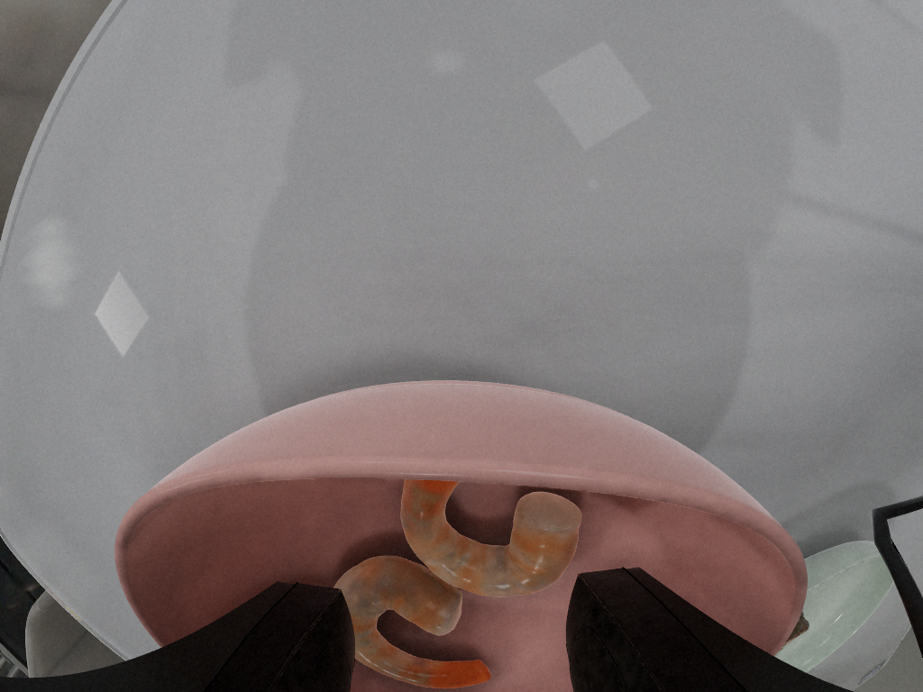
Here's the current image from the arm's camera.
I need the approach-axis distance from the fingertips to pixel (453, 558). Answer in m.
0.021
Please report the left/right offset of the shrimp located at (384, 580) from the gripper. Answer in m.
left 0.020
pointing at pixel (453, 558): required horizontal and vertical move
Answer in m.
left 0.002 and up 0.003
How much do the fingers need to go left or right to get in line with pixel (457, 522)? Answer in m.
left 0.001
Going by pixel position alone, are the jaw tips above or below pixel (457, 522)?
Below.
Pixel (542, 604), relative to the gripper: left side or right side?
right
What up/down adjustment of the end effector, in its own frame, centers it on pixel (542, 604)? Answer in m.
down 0.025
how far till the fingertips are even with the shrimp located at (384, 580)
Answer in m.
0.024
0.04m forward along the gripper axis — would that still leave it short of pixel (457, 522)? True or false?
False.
